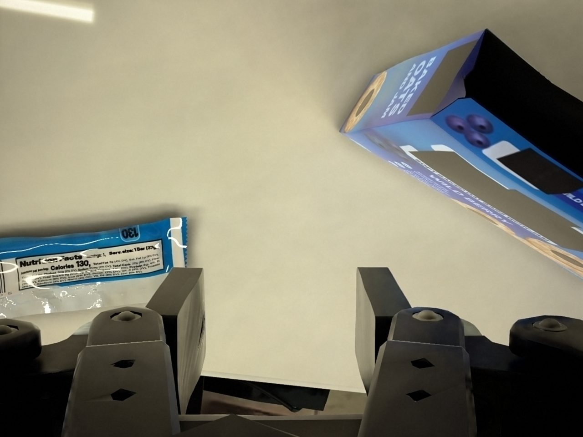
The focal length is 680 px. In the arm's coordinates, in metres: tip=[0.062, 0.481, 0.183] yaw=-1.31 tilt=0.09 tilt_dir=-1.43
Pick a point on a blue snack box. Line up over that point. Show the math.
Blue snack box: pixel (489, 122)
Spot straight below the gripper: (251, 175)
Gap right in the image: about 0.071 m
Gap up in the image: about 0.039 m
Image right, in the arm's axes = (cos(yaw), sin(yaw)) = (cos(-1.31), sin(-1.31)) = (0.258, -0.966)
Image up, in the arm's axes = (-sin(yaw), cos(yaw)) = (0.966, 0.258)
Move = gap right * image right + gap up * image up = 0.071 * (0.258, -0.966) + 0.039 * (0.966, 0.258) = (0.056, -0.059) m
Goal = tip + move = (0.062, 0.481) + (0.056, -0.059) = (0.118, 0.422) m
Distance to move = sqrt(0.056^2 + (-0.059)^2) = 0.081 m
Lined up already (within 0.02 m)? 0.081 >= 0.02, so no
